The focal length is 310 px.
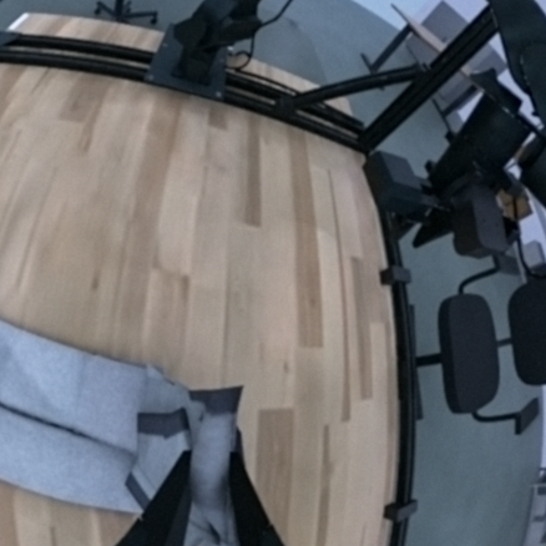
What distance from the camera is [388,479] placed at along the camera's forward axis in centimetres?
37.1

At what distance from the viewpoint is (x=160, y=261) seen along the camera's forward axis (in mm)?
321

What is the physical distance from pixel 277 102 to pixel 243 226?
23.7 cm

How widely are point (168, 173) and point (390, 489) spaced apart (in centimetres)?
55.5

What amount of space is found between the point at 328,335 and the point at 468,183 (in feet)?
0.822

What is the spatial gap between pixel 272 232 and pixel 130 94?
0.300m

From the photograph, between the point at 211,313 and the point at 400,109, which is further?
the point at 400,109

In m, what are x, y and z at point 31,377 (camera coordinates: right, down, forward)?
(-0.220, 0.106, 0.214)

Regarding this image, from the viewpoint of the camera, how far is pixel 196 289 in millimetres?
332

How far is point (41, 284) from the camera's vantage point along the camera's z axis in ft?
0.821

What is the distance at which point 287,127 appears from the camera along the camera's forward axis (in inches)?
19.38

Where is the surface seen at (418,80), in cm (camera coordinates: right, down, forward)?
(24.4, -29.6, 38.7)

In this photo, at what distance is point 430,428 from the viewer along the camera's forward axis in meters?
1.454

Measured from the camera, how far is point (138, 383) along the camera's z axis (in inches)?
9.24

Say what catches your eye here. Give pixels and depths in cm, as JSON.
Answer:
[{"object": "folded garment", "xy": [15, 425], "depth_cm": 19.1}]

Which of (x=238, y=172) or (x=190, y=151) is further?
(x=238, y=172)

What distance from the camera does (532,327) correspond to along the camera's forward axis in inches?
38.89
